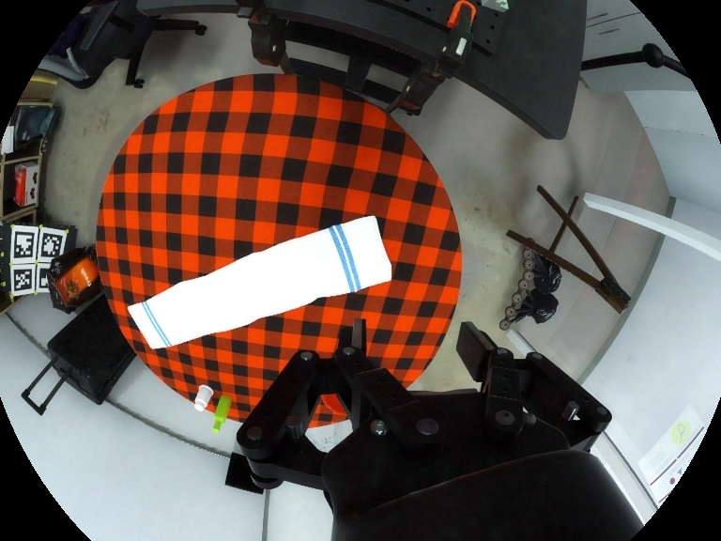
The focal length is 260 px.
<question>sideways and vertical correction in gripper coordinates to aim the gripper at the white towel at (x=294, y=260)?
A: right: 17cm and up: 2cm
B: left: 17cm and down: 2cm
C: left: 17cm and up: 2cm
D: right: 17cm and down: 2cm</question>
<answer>B</answer>
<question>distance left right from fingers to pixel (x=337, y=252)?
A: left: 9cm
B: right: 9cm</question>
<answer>A</answer>
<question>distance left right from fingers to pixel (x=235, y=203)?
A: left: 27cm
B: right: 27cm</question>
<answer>A</answer>
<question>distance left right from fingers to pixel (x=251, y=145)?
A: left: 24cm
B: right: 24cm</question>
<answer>A</answer>
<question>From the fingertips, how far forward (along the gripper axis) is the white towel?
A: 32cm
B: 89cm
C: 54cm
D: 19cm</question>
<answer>A</answer>
